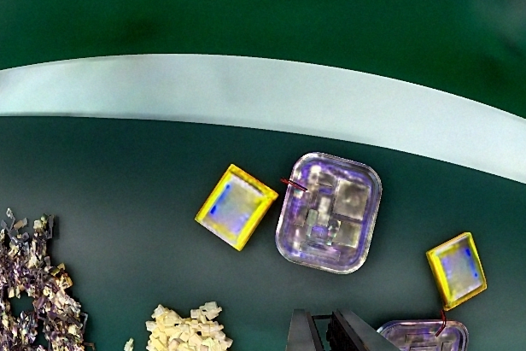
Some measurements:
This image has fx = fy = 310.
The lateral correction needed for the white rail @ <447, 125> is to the right.
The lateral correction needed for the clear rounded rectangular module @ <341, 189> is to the right.
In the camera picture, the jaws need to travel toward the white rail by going up.
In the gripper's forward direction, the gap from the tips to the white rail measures 2 centimeters.
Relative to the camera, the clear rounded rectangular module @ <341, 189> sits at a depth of 14 centimeters.
